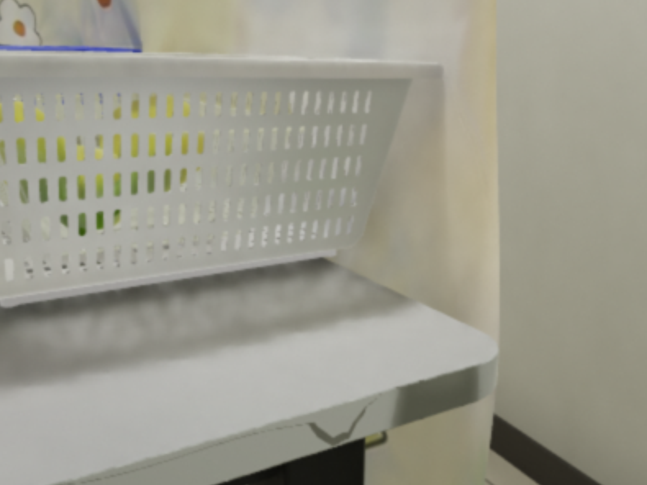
Compare the depth of point (606,326) and point (346,87); which is closer to the camera?
Answer: Point (346,87).
Which one is closer to the lens, point (13,435) or point (338,251), in this image?
Answer: Point (13,435).
Is it point (131,274) or point (598,308) that's farther from the camera?
Answer: Point (598,308).
please estimate depth for point (390,312)
Answer: 31.9cm.
Any idea how far point (13,435) is from point (338,251)?
Answer: 23.2cm.
